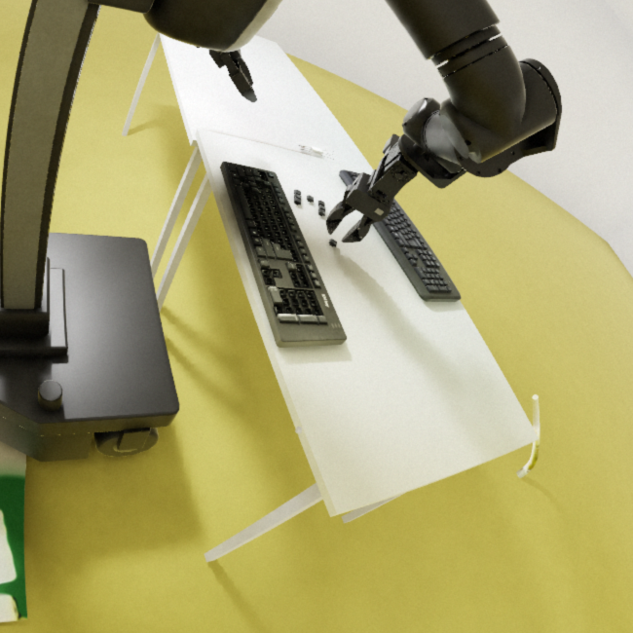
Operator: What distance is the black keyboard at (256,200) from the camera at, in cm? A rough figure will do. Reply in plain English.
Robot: The z-distance from the camera to the black keyboard at (256,200) is 91 cm.
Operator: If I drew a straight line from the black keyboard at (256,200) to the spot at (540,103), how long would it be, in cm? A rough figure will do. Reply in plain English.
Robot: Going straight from the black keyboard at (256,200) to the spot at (540,103) covers 63 cm.
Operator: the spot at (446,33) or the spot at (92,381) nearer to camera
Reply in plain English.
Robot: From the camera's viewpoint, the closer of the spot at (446,33) and the spot at (92,381) is the spot at (446,33).
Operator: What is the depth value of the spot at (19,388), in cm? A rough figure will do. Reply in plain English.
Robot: Looking through the camera, the spot at (19,388) is about 82 cm away.
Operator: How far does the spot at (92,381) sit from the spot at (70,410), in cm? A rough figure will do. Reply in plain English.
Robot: Going straight from the spot at (70,410) to the spot at (92,381) covers 9 cm.
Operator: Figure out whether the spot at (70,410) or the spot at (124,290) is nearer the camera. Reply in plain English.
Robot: Looking at the spot at (124,290) and the spot at (70,410), the camera sits closer to the spot at (70,410).
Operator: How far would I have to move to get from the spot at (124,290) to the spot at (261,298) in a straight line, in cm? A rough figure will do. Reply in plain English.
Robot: The distance separating the spot at (124,290) and the spot at (261,298) is roughly 57 cm.
